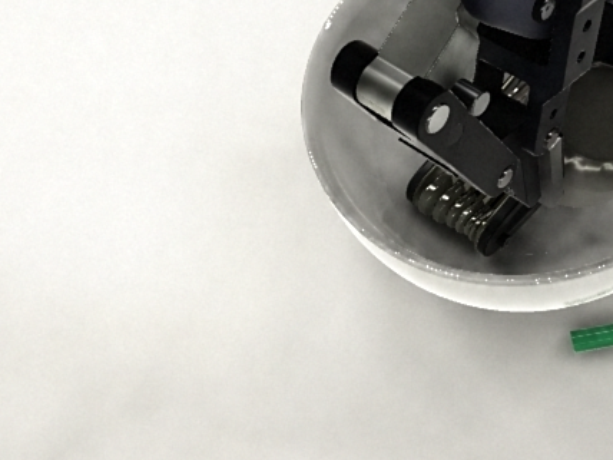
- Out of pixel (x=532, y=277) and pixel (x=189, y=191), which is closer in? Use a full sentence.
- Of pixel (x=532, y=277) and pixel (x=189, y=191), the one in front from the camera's view is pixel (x=532, y=277).
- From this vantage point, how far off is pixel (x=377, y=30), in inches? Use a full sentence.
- Looking through the camera, pixel (x=377, y=30) is about 11.9in away.
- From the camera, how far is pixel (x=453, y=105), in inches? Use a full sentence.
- The distance between the lens and pixel (x=453, y=105) is 6.0in.
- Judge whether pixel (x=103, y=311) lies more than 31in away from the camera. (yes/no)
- No.
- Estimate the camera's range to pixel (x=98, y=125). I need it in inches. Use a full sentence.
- From the viewpoint of this photo, pixel (x=98, y=125) is 16.2in away.
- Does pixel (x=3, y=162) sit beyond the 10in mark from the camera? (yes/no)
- Yes.
